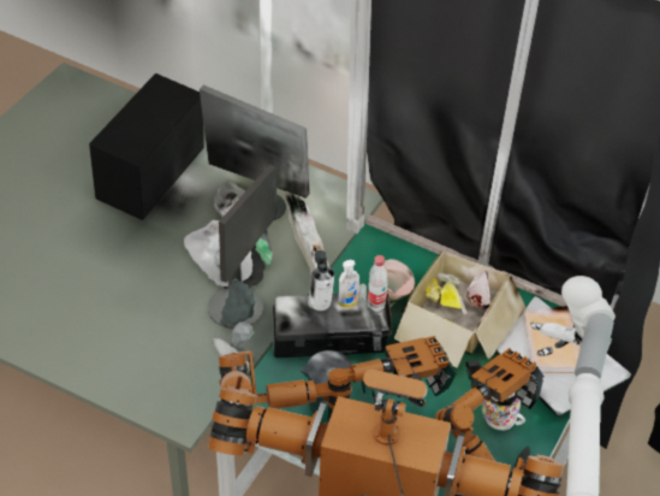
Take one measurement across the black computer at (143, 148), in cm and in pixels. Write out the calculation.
Real size ≈ 51.1 cm
Edges: (100, 201), (194, 89)
Apparent size = √((194 − 100)² + (201 − 89)²) = 146 px
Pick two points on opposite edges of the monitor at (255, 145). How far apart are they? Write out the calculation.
Real size ≈ 38.8 cm
Edges: (203, 123), (308, 167)
Apparent size = √((308 − 203)² + (167 − 123)²) = 114 px
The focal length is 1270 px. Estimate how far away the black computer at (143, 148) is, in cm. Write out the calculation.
Depth = focal length × real size / apparent size = 1270 × 51.1 / 146 = 444.5 cm
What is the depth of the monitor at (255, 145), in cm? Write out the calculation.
Depth = focal length × real size / apparent size = 1270 × 38.8 / 114 = 432.2 cm
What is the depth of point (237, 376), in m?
3.347
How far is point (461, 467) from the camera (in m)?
3.181
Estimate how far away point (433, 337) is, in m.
3.757
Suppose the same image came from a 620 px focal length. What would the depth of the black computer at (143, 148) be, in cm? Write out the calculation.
Depth = focal length × real size / apparent size = 620 × 51.1 / 146 = 217.0 cm
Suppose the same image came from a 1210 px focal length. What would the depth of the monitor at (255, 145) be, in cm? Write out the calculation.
Depth = focal length × real size / apparent size = 1210 × 38.8 / 114 = 411.8 cm
